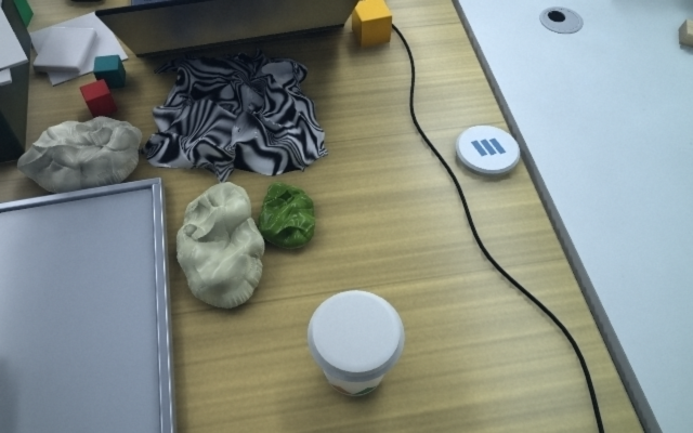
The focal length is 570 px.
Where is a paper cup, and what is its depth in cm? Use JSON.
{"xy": [373, 331], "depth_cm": 45.7}
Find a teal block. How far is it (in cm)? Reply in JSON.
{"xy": [103, 69], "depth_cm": 70.4}
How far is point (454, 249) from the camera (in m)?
0.598
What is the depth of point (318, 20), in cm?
74.3
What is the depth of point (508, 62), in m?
0.763
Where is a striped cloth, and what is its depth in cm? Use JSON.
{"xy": [230, 119], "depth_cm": 65.8}
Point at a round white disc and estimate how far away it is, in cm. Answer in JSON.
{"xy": [476, 146], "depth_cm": 66.4}
